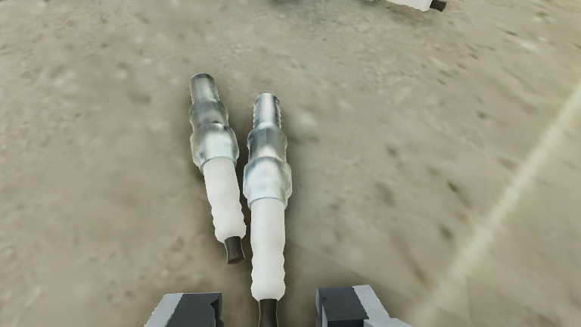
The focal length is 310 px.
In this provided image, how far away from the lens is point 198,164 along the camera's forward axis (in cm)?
11.0

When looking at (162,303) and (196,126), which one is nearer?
(162,303)

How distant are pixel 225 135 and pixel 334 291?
6.4 cm

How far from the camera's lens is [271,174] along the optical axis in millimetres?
102

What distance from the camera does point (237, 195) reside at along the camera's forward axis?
103 millimetres

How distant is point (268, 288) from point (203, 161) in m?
0.048

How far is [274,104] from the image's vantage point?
126 millimetres

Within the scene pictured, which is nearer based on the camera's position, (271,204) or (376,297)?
(376,297)

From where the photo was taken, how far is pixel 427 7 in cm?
16.7

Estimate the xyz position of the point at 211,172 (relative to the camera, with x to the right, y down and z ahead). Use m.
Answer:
(-0.027, 0.003, 0.104)

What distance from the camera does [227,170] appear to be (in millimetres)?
105

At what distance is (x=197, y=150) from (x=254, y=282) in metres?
0.049

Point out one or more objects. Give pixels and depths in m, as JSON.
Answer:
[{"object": "spark plug", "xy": [264, 174], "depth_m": 0.101}]

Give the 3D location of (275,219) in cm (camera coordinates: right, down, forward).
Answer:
(-0.5, 1.7, 9.6)

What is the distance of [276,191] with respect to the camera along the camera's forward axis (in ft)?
0.330

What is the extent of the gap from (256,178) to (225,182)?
10 mm

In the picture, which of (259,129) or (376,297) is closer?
(376,297)

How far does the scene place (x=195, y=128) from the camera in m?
0.116
